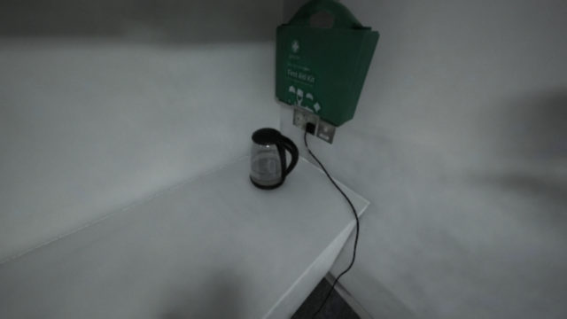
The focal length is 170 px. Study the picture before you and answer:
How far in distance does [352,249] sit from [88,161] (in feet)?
3.672

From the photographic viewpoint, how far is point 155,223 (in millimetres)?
578

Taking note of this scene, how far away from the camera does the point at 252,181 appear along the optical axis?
0.735 meters

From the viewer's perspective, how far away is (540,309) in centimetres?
41.6

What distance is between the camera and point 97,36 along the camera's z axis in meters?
0.388

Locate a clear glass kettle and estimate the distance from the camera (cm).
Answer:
[266,143], 59.5 cm

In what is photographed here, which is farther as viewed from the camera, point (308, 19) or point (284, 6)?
point (284, 6)

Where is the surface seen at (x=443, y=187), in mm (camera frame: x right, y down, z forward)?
(452, 79, 471)

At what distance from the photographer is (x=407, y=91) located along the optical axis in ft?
1.468

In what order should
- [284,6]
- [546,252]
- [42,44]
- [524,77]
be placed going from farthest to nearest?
[284,6] → [546,252] → [42,44] → [524,77]

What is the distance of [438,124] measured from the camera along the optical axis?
0.427m

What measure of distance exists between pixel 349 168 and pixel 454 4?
0.505 meters

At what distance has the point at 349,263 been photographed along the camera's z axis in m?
0.951

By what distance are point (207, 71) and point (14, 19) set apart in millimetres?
361

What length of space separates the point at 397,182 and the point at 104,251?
0.949m

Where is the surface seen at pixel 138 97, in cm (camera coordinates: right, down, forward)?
(-42.5, -18.3, 48.8)

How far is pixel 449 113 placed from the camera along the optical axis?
403 millimetres

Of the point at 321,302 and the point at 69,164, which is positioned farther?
the point at 321,302
